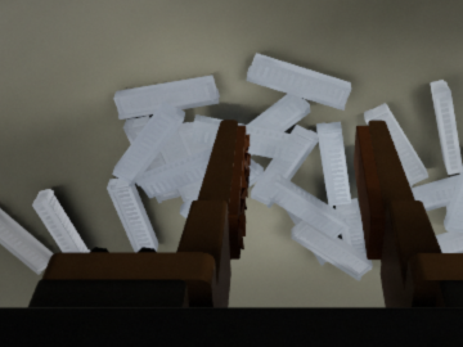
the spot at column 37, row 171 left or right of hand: left
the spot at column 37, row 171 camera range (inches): 8.9
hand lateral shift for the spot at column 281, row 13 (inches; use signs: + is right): -0.2
